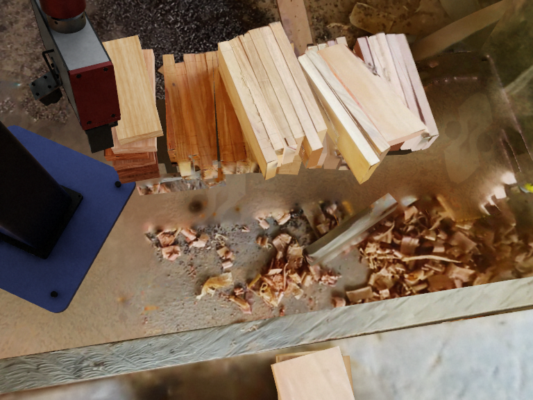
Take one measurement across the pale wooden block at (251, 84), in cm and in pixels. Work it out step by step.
Actual size ~ 24.0 cm
Edges: (233, 38), (281, 160)
Size in the image = sqrt((281 - 233)**2 + (160 - 38)**2) = 131 px
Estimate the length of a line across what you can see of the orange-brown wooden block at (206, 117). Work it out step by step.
Actual size ~ 25.0 cm
Edges: (203, 52), (209, 178)
Size in the image = sqrt((209 - 203)**2 + (178 - 52)**2) = 126 px
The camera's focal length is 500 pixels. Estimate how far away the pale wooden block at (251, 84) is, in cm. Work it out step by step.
Distance = focal length * actual size / size in the image = 500 * 24.0 / 131 = 91.6 cm
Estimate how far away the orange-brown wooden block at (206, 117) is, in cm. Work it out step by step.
Distance = focal length * actual size / size in the image = 500 * 25.0 / 126 = 99.2 cm
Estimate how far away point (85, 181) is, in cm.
140.4
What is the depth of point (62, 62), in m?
0.489
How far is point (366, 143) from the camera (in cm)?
84.9
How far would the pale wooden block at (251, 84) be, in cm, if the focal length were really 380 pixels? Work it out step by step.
Distance = focal length * actual size / size in the image = 380 * 24.0 / 131 = 69.6 cm
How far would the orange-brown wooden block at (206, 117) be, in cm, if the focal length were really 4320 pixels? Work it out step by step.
Distance = focal length * actual size / size in the image = 4320 * 25.0 / 126 = 857.1 cm
